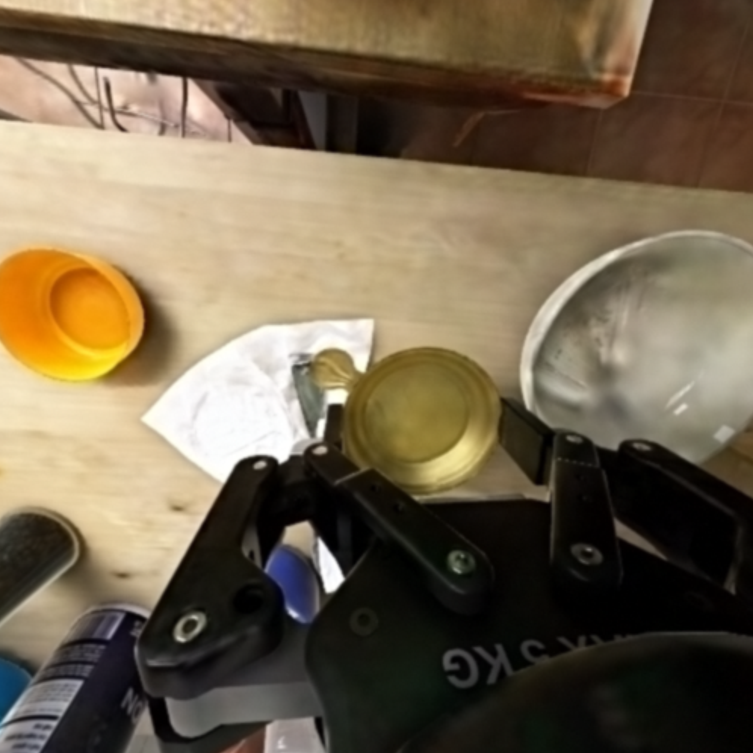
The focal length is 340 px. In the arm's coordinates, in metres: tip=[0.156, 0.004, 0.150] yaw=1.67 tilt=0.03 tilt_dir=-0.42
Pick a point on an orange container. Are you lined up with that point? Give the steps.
Orange container: at (89, 301)
Going straight down, the gripper lands at: (397, 366)
Offset right in the picture: about -0.195 m
Offset up in the picture: about 0.048 m
Picture right, in the arm's axes = (cos(yaw), sin(yaw)) = (cos(1.67), sin(1.67)) = (-0.099, 0.995)
Picture up, in the arm's axes = (-sin(yaw), cos(yaw)) = (-0.995, -0.099)
Move = offset right * picture right + offset up * picture up = -0.195 * (-0.099, 0.995) + 0.048 * (-0.995, -0.099) = (-0.028, -0.199) m
Target = tip + move = (0.156, 0.004) + (-0.028, -0.199) = (0.128, -0.195) m
Length of the move = sqrt((-0.028)^2 + (-0.199)^2) = 0.201 m
Lined up (within 0.02 m)? 0.201 >= 0.02, so no
